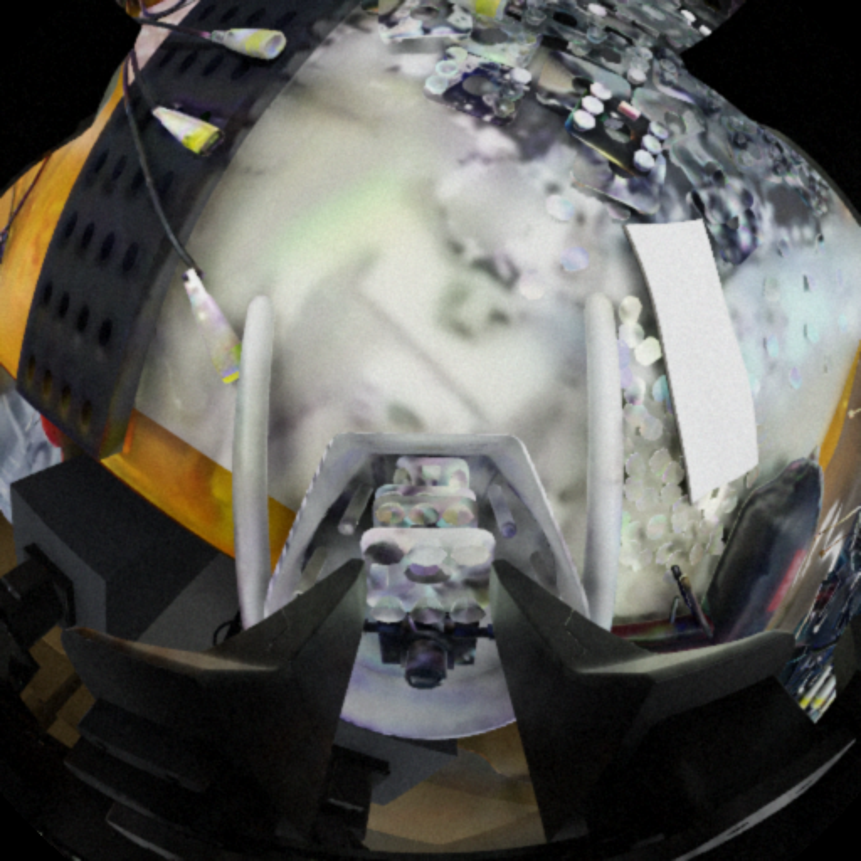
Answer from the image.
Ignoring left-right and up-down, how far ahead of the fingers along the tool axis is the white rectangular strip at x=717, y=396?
2.4 inches.

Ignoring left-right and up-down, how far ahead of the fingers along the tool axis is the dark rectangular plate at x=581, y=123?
2.3 inches.

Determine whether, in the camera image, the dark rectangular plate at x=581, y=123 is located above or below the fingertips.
Above.

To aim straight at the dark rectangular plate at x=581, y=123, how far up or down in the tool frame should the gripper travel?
6.6 inches up.

